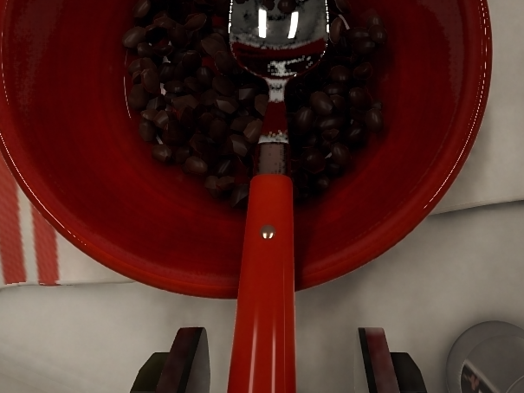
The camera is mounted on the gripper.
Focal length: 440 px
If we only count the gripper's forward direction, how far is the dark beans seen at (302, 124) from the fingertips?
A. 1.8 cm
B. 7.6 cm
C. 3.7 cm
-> B
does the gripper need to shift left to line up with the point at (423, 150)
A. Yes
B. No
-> B
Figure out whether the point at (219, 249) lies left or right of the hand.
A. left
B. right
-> A
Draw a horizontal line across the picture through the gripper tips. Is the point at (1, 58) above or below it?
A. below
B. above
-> B
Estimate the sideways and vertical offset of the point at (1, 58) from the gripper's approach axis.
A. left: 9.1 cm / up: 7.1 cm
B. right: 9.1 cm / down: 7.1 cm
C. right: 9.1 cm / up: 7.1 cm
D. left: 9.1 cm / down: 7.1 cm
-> A
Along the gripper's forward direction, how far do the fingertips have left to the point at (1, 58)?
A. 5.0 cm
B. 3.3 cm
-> A
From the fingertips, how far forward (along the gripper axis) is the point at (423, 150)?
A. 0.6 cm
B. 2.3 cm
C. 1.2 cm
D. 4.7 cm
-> D
